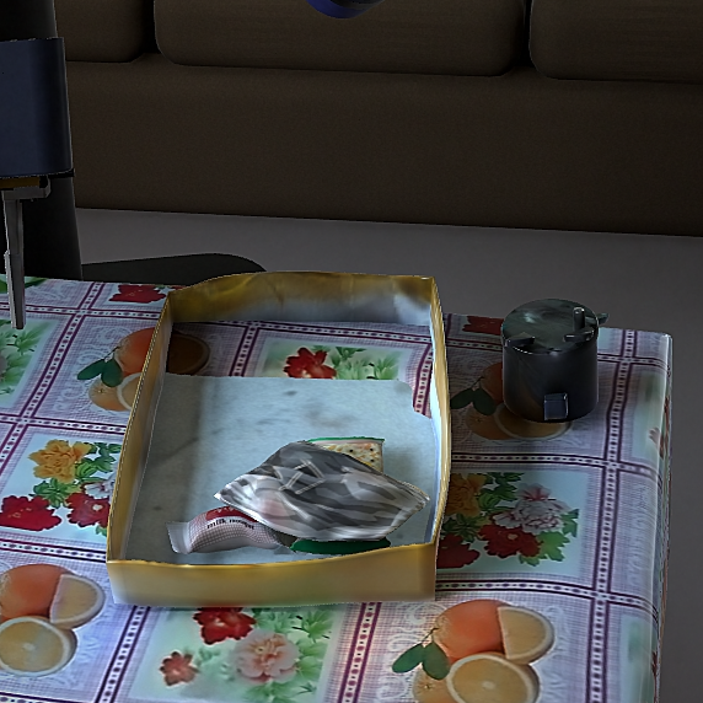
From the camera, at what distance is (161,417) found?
1.128 m

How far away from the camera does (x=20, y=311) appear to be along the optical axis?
43.40 inches

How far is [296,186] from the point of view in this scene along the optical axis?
114.82 inches

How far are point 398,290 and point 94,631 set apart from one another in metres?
0.352

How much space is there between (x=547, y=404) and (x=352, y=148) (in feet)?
5.981

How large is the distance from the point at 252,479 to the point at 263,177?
1.939 metres

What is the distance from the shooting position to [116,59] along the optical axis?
2.851 m

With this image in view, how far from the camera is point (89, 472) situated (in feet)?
3.555

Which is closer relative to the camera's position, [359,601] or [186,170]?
[359,601]

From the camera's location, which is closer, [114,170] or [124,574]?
[124,574]

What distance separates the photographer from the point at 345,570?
0.947 metres

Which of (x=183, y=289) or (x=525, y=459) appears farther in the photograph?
(x=183, y=289)

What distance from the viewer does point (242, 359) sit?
1180 millimetres

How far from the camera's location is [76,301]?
1.246m

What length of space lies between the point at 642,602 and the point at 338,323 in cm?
33.7

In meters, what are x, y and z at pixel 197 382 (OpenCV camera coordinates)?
(-0.103, 0.021, 1.162)

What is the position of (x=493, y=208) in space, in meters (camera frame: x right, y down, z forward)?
(0.236, -0.238, 2.895)
